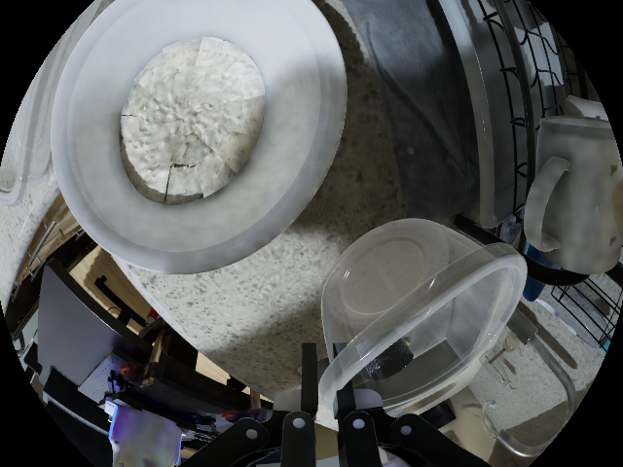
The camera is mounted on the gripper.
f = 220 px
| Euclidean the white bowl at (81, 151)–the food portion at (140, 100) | 5 centimeters |
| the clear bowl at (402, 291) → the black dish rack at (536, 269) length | 14 centimeters |
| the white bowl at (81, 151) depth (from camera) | 6 centimeters |
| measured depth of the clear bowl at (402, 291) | 8 centimeters |
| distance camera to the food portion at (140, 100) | 8 centimeters |
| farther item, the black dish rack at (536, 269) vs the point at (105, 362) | the point at (105, 362) |
